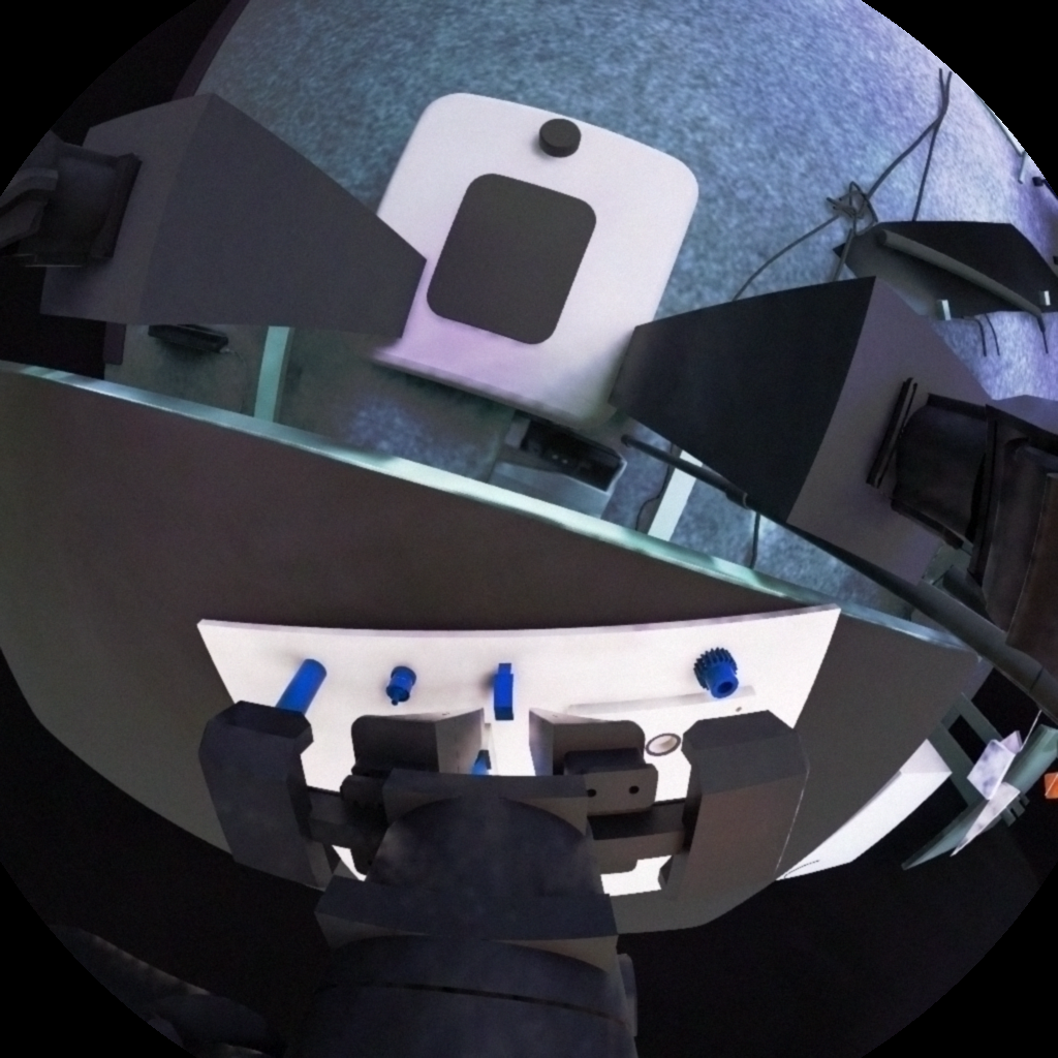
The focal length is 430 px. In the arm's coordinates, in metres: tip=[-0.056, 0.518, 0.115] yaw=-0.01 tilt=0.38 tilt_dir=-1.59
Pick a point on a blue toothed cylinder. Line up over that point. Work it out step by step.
Blue toothed cylinder: at (715, 673)
Going straight down, the gripper lands at: (508, 679)
Gap right in the image ≈ 0.104 m
Gap up in the image ≈ 0.011 m
Image right, in the arm's axes = (cos(yaw), sin(yaw)) = (cos(-0.01), sin(-0.01)) = (1.000, -0.010)
Image up, in the arm's axes = (-sin(yaw), cos(yaw)) = (0.010, 1.000)
Move = gap right × image right + gap up × image up = 0.104 × (1.000, -0.010) + 0.011 × (0.010, 1.000) = (0.104, 0.010) m
Target = tip + move = (-0.056, 0.518) + (0.104, 0.010) = (0.048, 0.528) m
Distance to move = √(0.104² + 0.010²) = 0.104 m
Lined up already (within 0.02 m)? 0.104 ≥ 0.02, so no
